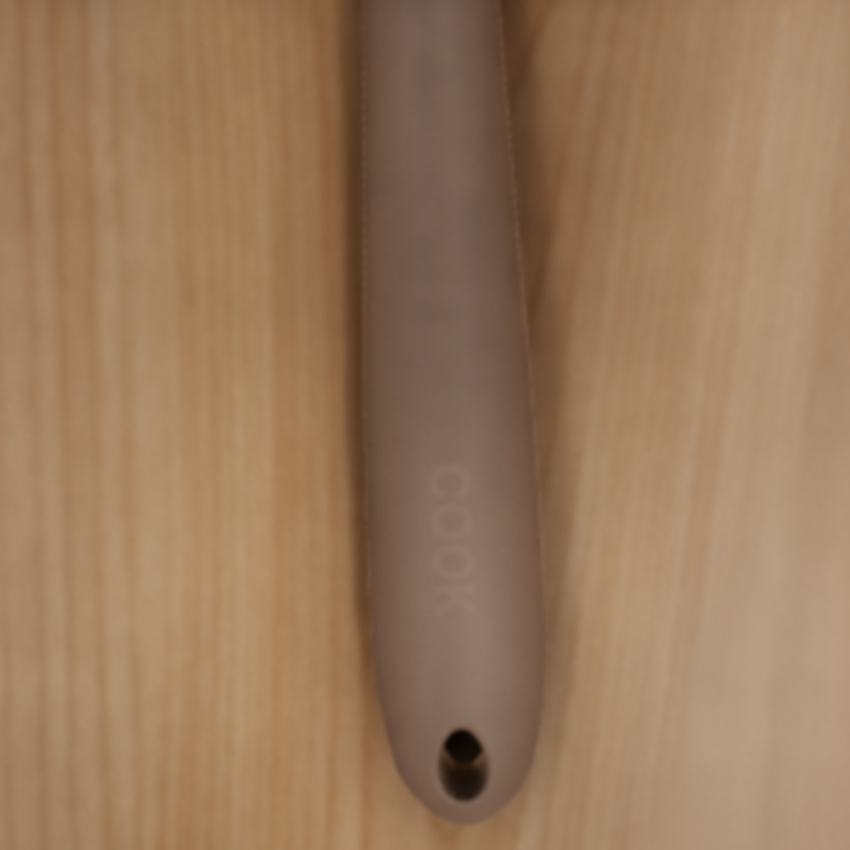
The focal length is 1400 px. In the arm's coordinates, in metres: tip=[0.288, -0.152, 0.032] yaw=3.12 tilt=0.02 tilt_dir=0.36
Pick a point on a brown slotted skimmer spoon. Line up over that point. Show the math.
Brown slotted skimmer spoon: pixel (473, 473)
Going straight down, the gripper lands at: (467, 509)
Offset right in the picture ≈ 0.000 m
Offset up in the picture ≈ 0.005 m
Picture right, in the arm's axes = (cos(yaw), sin(yaw)) = (cos(3.12), sin(3.12)) = (-1.000, 0.022)
Picture up, in the arm's axes = (-sin(yaw), cos(yaw)) = (-0.022, -1.000)
Move = offset right * picture right + offset up * picture up = 0.000 * (-1.000, 0.022) + 0.005 * (-0.022, -1.000) = (0.000, -0.005) m
Goal = tip + move = (0.288, -0.152) + (0.000, -0.005) = (0.288, -0.157) m
Distance to move = sqrt(0.000^2 + (-0.005)^2) = 0.005 m
Lined up before moving (within 0.02 m)? 0.005 < 0.02, so yes
